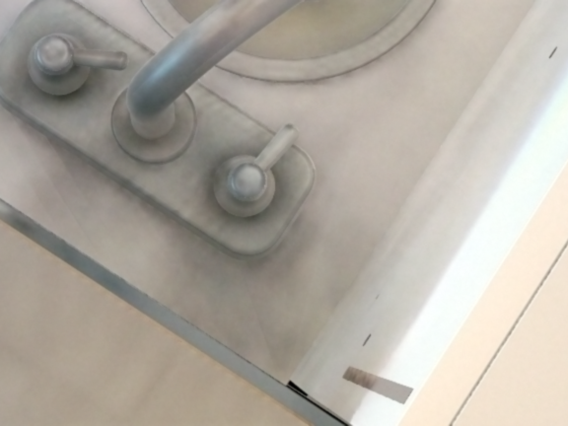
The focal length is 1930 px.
Operator: Estimate the real-world distance between the spot at pixel column 85, row 265 and the spot at pixel column 417, row 99. Give it in m.
Robot: 0.345 m
Operator: Tell me if the tap handle near column 53, row 54 is farther away than the spot at pixel column 453, row 255. Reply YES or NO.
Robot: YES
Operator: need distance the tap handle near column 53, row 54 to the spout near column 161, row 95
Give it in m.
Robot: 0.098 m
